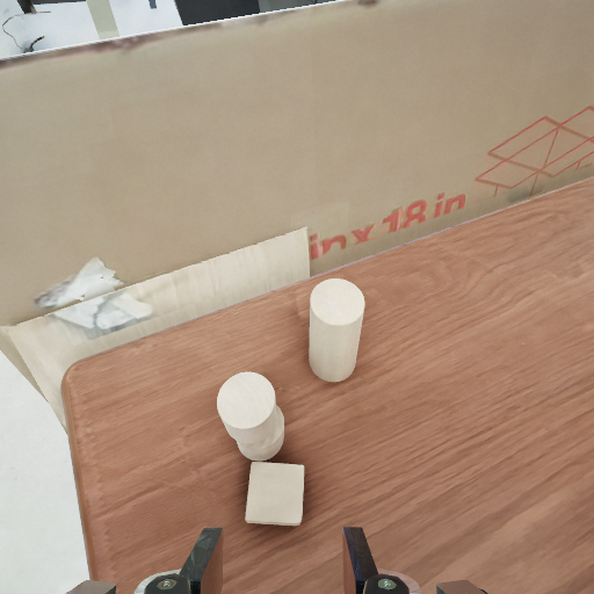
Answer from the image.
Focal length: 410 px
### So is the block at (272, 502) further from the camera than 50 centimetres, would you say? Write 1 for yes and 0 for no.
0

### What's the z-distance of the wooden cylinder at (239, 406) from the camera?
approximately 20.0 centimetres

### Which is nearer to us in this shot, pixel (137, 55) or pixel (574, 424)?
pixel (137, 55)

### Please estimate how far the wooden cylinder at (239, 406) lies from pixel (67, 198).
approximately 14.9 centimetres

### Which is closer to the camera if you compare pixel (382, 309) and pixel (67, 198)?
pixel (67, 198)

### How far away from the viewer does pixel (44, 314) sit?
approximately 26.7 centimetres

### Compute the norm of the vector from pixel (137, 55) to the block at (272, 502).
approximately 23.6 centimetres

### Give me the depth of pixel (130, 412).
approximately 25.7 centimetres

